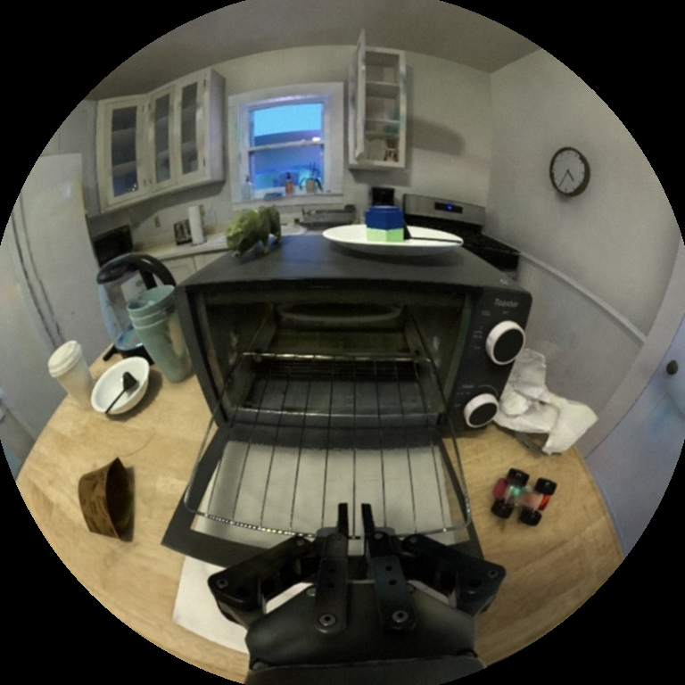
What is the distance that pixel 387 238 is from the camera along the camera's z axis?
250 mm

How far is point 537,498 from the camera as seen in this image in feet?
0.565

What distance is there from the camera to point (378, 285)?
19.4 centimetres

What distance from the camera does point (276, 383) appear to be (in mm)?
346

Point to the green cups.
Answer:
(163, 349)

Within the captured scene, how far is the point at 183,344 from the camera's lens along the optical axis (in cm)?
35.6

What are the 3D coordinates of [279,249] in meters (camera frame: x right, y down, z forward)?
(-0.079, -0.117, 0.285)

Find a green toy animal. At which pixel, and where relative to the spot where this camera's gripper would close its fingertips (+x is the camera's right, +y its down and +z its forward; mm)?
(266,220), offset (-99, -267, 116)

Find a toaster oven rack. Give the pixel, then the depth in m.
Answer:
(309, 536), 0.143 m

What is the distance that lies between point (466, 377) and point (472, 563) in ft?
0.638

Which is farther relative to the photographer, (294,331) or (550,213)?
(550,213)

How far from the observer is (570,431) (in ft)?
0.760

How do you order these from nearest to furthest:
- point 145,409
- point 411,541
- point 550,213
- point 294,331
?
point 411,541, point 145,409, point 294,331, point 550,213

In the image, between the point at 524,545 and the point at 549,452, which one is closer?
the point at 524,545

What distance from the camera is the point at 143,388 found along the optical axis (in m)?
0.316

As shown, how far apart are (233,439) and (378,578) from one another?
237 mm

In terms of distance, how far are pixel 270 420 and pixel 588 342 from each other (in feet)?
5.037

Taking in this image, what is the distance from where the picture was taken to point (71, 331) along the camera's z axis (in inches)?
27.88

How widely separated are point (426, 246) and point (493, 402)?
7.09 inches

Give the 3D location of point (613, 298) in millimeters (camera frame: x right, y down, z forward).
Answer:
(1338, -218, 660)
